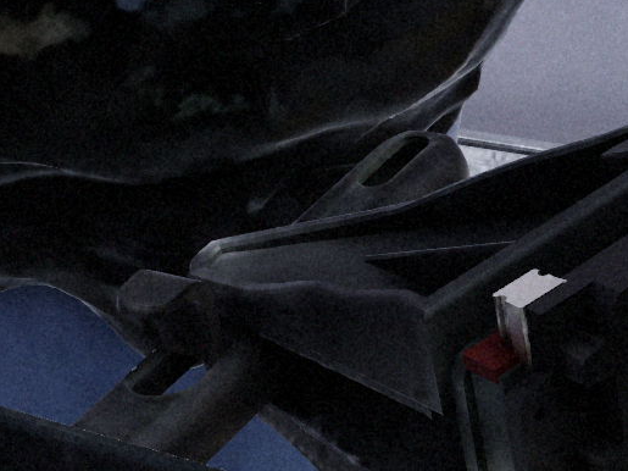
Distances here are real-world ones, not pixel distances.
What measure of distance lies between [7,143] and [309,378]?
110mm

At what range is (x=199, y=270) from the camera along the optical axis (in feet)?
1.250

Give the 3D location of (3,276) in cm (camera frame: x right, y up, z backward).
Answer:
(-7.5, -1.0, -49.5)

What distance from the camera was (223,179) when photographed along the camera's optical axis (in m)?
0.497

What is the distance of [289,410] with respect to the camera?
1.223ft

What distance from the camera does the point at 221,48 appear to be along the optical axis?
0.465 meters

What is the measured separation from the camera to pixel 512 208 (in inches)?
14.67

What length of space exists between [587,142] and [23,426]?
0.366ft

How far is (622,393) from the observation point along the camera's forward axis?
0.314m

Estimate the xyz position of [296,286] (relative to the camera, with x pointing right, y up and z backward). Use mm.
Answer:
(-3, -9, -351)

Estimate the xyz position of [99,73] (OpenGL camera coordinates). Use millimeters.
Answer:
(-48, 36, -455)

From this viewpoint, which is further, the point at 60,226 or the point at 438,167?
the point at 60,226

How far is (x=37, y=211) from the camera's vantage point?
49.0 cm

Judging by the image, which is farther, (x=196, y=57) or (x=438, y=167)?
(x=196, y=57)

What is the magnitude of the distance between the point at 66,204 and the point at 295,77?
65mm

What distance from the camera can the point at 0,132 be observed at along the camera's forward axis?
17.82 inches

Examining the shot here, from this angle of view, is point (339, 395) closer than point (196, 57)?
Yes

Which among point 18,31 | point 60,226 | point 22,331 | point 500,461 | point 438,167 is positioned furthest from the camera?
point 22,331

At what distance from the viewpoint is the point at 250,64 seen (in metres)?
0.468

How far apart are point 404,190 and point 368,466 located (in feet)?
0.228

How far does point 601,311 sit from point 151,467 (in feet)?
0.273

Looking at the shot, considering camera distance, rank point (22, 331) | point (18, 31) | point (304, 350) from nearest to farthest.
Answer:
point (304, 350)
point (18, 31)
point (22, 331)

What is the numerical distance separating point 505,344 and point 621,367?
1.8 cm
